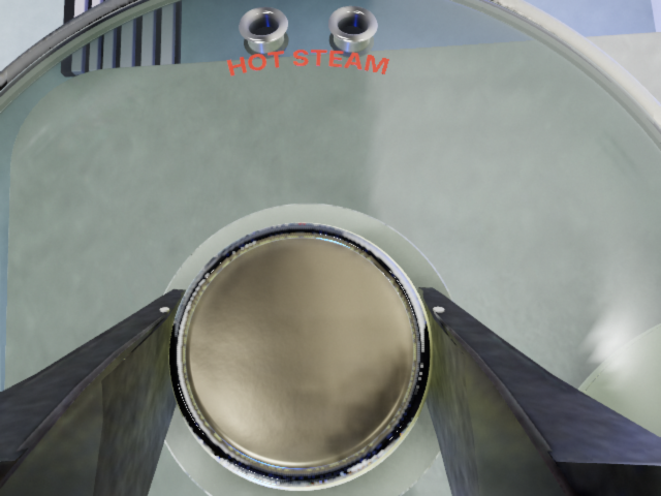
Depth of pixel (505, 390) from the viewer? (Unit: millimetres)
Approx. 80 mm

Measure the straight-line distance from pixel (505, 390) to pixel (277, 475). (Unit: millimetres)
Approx. 40 mm

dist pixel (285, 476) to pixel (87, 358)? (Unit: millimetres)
Approx. 36 mm

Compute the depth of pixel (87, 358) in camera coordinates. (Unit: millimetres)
Approx. 92 mm

